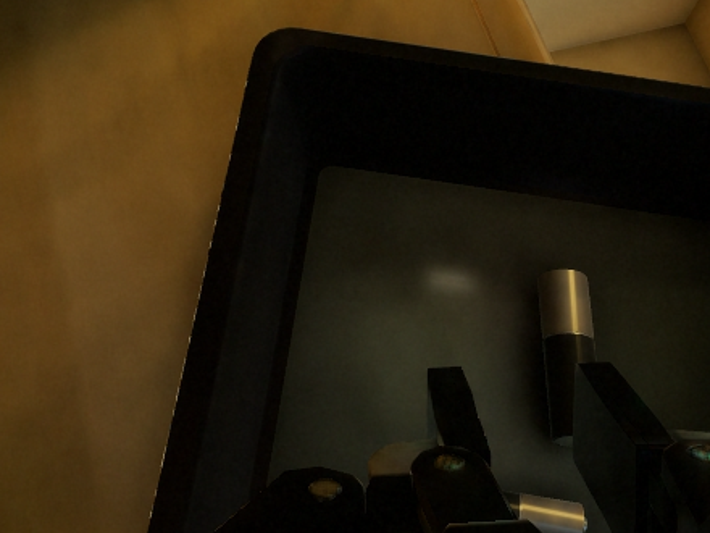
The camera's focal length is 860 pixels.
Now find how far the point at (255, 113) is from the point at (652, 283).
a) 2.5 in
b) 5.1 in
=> b)
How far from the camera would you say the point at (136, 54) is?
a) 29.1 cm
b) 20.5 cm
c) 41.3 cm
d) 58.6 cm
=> a)
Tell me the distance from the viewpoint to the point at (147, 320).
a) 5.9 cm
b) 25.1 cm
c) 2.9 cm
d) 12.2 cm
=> b)
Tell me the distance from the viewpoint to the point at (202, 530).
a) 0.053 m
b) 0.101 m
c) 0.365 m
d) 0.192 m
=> d)
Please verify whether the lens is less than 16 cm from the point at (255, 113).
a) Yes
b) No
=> b)
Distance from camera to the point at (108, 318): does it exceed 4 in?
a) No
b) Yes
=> b)
